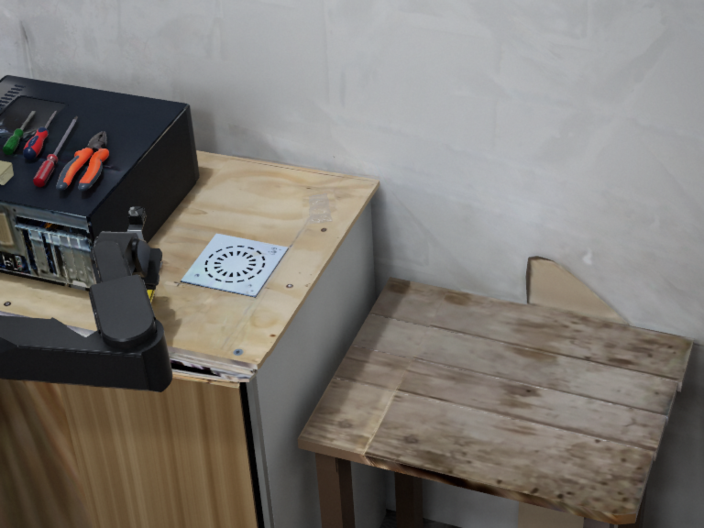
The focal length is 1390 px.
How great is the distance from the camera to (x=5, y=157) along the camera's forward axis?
2.61m

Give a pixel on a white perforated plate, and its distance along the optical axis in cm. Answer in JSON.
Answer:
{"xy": [225, 274], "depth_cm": 258.2}

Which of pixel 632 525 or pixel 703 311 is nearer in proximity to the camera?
pixel 703 311

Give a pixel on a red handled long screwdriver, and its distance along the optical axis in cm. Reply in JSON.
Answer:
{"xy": [48, 169], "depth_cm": 253.3}

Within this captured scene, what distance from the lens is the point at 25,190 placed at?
2.52 m

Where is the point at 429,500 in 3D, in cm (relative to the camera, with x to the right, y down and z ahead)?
(18.6, 56.9, 333.5)

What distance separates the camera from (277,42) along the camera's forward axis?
8.859 ft

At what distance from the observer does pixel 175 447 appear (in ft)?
8.26

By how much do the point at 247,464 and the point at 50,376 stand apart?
1.738ft

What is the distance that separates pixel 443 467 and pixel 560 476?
20.8cm

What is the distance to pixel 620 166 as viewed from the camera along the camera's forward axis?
2.58 m

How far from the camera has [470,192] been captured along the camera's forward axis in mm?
2745

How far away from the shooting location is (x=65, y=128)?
2681 millimetres

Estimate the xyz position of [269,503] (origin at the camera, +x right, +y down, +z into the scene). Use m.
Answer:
(-0.154, 0.446, 2.584)

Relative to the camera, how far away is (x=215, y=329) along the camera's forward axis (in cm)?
245.7

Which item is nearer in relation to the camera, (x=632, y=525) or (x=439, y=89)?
(x=439, y=89)

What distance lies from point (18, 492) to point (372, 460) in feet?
2.54

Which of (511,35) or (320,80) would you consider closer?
(511,35)

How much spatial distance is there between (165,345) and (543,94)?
0.91 m
